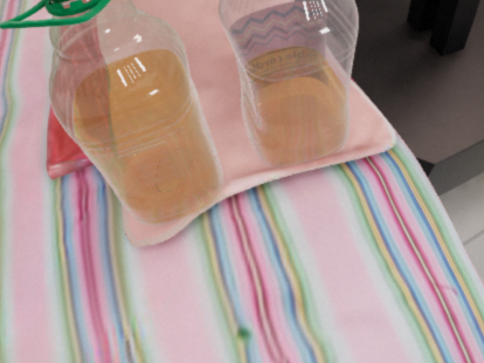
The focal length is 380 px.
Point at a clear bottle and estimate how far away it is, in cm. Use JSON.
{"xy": [112, 45], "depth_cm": 25.4}
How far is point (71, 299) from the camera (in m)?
0.382
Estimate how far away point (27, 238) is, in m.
0.437
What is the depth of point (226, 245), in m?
0.387
